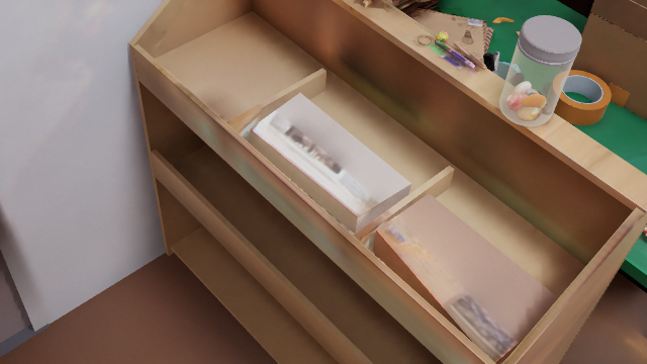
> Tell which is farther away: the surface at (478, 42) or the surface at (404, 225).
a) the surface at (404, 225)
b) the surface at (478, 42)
b
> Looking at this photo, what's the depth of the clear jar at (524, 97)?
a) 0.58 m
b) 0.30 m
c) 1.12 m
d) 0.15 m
c
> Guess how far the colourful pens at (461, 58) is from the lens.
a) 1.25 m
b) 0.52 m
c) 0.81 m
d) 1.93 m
a
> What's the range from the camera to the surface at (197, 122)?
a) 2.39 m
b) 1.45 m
b
